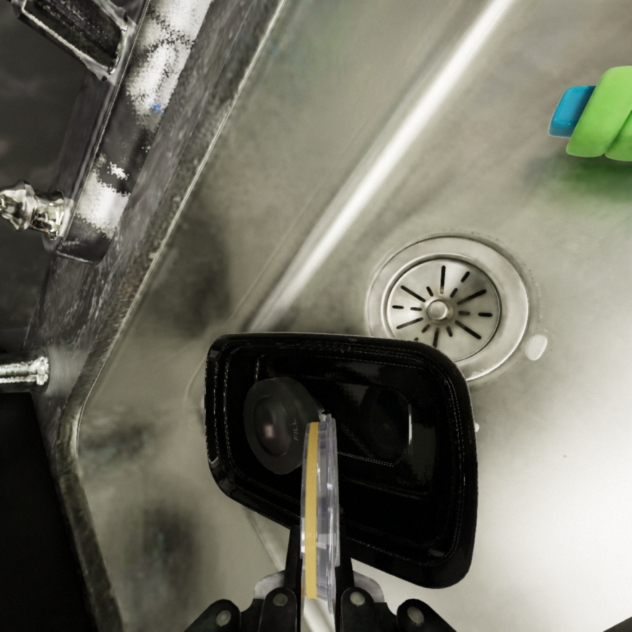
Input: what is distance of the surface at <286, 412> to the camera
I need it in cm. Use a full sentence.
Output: The surface at <286, 412> appears at a camera distance of 22.8 cm.
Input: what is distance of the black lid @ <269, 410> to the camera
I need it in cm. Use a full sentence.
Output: The black lid @ <269, 410> appears at a camera distance of 24.7 cm.
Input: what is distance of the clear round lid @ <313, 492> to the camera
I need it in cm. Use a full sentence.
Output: The clear round lid @ <313, 492> appears at a camera distance of 12.7 cm.
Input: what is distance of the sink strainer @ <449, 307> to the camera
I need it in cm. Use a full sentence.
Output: The sink strainer @ <449, 307> appears at a camera distance of 23.1 cm.
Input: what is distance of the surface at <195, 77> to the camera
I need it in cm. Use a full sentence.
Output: The surface at <195, 77> appears at a camera distance of 13.9 cm.
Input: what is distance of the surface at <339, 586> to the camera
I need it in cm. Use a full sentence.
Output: The surface at <339, 586> appears at a camera distance of 10.7 cm.
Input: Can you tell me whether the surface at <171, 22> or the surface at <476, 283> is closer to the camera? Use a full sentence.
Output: From the camera's viewpoint, the closer of the surface at <171, 22> and the surface at <476, 283> is the surface at <171, 22>.
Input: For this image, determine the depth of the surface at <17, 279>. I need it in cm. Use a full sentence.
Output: Looking through the camera, the surface at <17, 279> is about 23.0 cm away.
